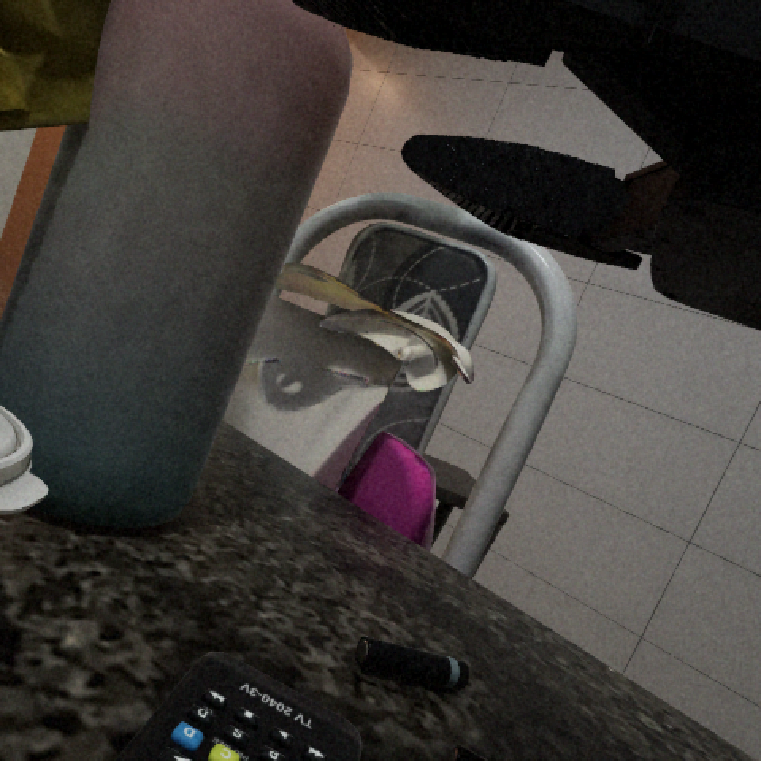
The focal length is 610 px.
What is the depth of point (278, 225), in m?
0.240
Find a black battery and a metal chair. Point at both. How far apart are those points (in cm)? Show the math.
Black battery: at (416, 665), depth ~ 22.0 cm
Metal chair: at (503, 457), depth ~ 50.4 cm
Gap across the image ~ 13.5 cm
Depth gap = 50.4 - 22.0 = 28.4 cm
Total distance = sqrt(gap across the image**2 + depth gap**2) = sqrt(13.5**2 + 28.4**2) = 31.4 cm
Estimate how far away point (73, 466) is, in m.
0.227
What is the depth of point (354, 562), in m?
0.315
